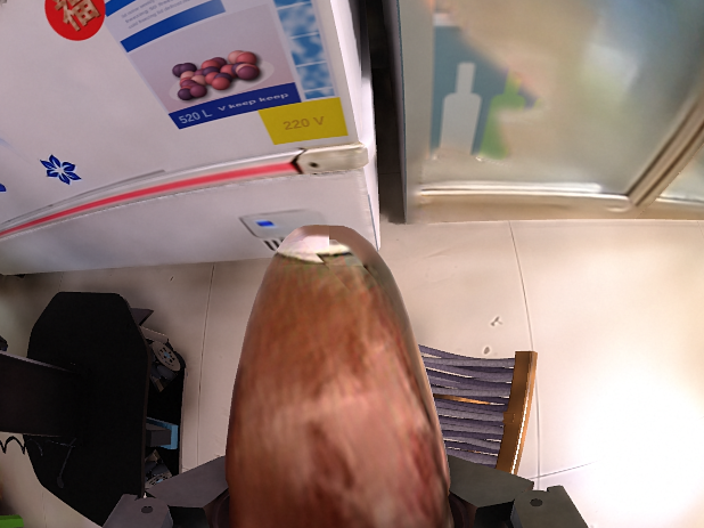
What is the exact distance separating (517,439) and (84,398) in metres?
0.78

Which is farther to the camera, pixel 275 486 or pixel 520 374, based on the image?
pixel 520 374

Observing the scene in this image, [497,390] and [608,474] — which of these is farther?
[608,474]

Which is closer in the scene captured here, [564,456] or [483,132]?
[483,132]

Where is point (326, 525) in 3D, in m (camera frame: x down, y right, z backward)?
(0.087, -0.008, -0.085)

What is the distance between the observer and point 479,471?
0.12m

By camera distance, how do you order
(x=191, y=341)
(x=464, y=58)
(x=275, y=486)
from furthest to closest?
(x=191, y=341)
(x=464, y=58)
(x=275, y=486)

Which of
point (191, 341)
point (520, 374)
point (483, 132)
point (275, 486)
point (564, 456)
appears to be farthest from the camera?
point (191, 341)

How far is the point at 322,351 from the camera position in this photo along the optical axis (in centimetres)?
14.3

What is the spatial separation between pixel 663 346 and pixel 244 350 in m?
1.00

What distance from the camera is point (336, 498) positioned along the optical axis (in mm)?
92

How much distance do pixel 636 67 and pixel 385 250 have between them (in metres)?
0.66

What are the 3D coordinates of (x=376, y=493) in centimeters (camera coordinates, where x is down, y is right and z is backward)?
(7.9, 0.9, -9.3)

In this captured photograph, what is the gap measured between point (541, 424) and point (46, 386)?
1.02 metres

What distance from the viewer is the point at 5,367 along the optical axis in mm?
305

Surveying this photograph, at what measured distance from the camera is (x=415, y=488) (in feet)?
0.32

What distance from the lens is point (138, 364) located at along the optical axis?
498 millimetres

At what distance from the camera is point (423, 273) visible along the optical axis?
0.76 m

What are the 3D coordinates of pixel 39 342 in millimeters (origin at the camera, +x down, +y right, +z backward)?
(208, -818, -554)

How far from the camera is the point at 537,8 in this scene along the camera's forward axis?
25.6 centimetres

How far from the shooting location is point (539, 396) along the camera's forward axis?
0.60 m

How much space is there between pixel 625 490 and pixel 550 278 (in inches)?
23.69

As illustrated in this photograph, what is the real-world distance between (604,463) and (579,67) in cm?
81.2
